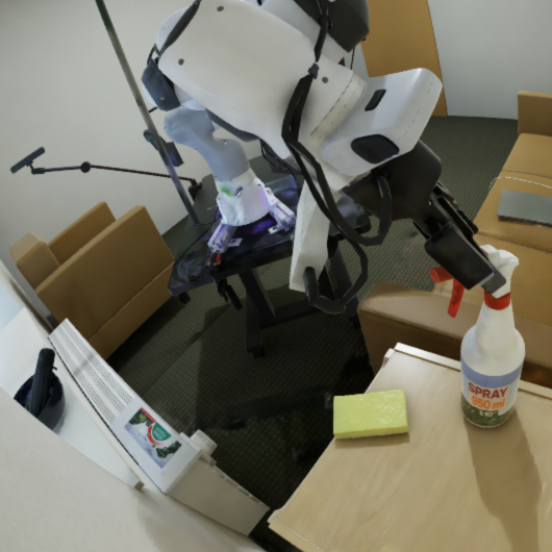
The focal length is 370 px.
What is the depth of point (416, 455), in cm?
50.9
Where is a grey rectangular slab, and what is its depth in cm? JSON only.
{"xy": [517, 206], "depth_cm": 131.8}
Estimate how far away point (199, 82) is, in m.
0.209
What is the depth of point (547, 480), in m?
0.416
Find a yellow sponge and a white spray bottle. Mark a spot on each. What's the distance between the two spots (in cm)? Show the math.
Yellow sponge: pixel (375, 410), depth: about 56.1 cm
White spray bottle: pixel (493, 402), depth: about 45.5 cm
Gap across the image: about 15.2 cm
Depth gap = 56.1 - 45.5 = 10.6 cm
Straight-line distance = sqrt(gap across the image^2 + depth gap^2) = sqrt(15.2^2 + 10.6^2) = 18.5 cm
